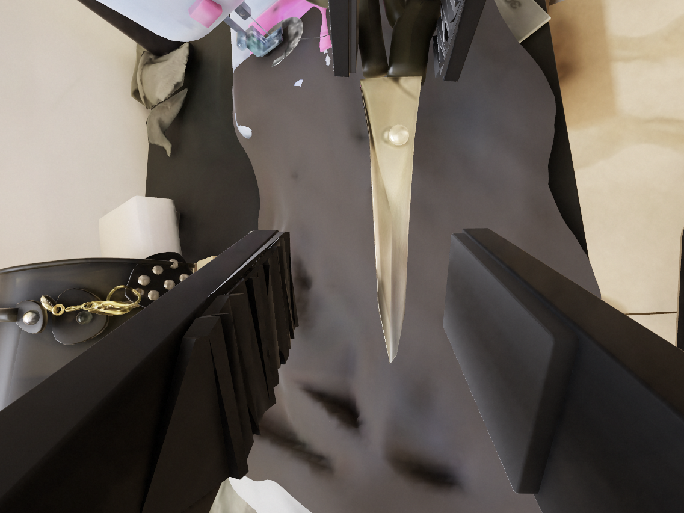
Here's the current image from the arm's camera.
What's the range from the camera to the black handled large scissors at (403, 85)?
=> It's about 14.2 cm away.
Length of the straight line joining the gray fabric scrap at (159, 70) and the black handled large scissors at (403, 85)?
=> About 49.7 cm.
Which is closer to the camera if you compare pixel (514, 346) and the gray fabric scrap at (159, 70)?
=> Pixel (514, 346) is nearer.
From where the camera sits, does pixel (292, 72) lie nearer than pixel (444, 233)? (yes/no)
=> no
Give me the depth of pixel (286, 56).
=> Depth: 27.9 cm.
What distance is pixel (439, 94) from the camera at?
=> 23.7 cm or so.
